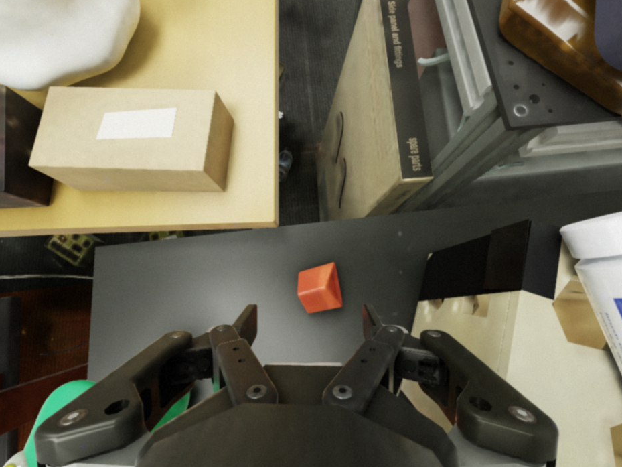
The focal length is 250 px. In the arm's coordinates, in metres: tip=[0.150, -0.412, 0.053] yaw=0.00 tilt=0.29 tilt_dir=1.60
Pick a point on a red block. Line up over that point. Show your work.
Red block: at (319, 282)
Where the gripper would land: (314, 306)
Offset right in the image ≈ 0.005 m
Offset up in the image ≈ 0.023 m
Image right, in the arm's axes = (cos(yaw), sin(yaw)) = (cos(0.00), sin(0.00)) = (1.000, 0.000)
Image up, in the arm's axes = (-sin(yaw), cos(yaw)) = (0.000, 1.000)
Move = offset right × image right + offset up × image up = 0.005 × (1.000, 0.000) + 0.023 × (0.000, 1.000) = (0.005, 0.023) m
Target = tip + move = (0.150, -0.412) + (0.005, 0.023) = (0.155, -0.389) m
Distance to move = √(0.005² + 0.023²) = 0.024 m
Lined up before the move (within 0.02 m)? 0.024 ≥ 0.02, so no
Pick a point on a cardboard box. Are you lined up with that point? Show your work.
Cardboard box: at (194, 155)
Where the gripper would land: (314, 306)
Offset right in the image ≈ -0.110 m
Offset up in the image ≈ 0.140 m
Image right, in the arm's axes = (cos(yaw), sin(yaw)) = (cos(0.00), sin(0.00)) = (1.000, 0.000)
Image up, in the arm's axes = (-sin(yaw), cos(yaw)) = (0.000, 1.000)
Move = offset right × image right + offset up × image up = -0.110 × (1.000, 0.000) + 0.140 × (0.000, 1.000) = (-0.110, 0.140) m
Target = tip + move = (0.150, -0.412) + (-0.110, 0.140) = (0.040, -0.272) m
Distance to move = √((-0.110)² + 0.140²) = 0.178 m
Lined up (within 0.02 m)? 0.178 ≥ 0.02, so no
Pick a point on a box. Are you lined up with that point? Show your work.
Box: at (383, 118)
Where the gripper would land: (314, 306)
Offset right in the image ≈ 0.114 m
Offset up in the image ≈ 0.301 m
Image right, in the arm's axes = (cos(yaw), sin(yaw)) = (cos(0.00), sin(0.00)) = (1.000, 0.000)
Image up, in the arm's axes = (-sin(yaw), cos(yaw)) = (0.000, 1.000)
Move = offset right × image right + offset up × image up = 0.114 × (1.000, 0.000) + 0.301 × (0.000, 1.000) = (0.114, 0.301) m
Target = tip + move = (0.150, -0.412) + (0.114, 0.301) = (0.264, -0.111) m
Distance to move = √(0.114² + 0.301²) = 0.322 m
Lined up (within 0.02 m)? 0.322 ≥ 0.02, so no
